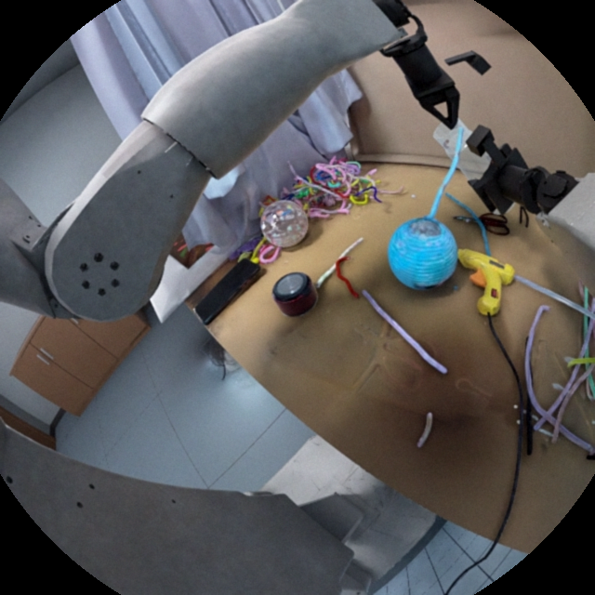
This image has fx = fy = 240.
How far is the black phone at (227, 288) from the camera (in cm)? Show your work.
Actual size ≈ 16.9 cm
Opposite edges: (199, 318), (254, 262)
Apparent size = √((254 - 199)² + (318 - 262)²) = 78 px
Depth = focal length × actual size / apparent size = 240 × 16.9 / 78 = 52.0 cm
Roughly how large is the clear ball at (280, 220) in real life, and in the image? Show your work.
Actual size ≈ 10.2 cm
Opposite edges: (267, 207), (301, 240)
Apparent size = √((301 - 267)² + (240 - 207)²) = 47 px
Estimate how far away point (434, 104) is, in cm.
23.1
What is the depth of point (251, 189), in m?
0.519
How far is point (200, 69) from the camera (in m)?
0.101
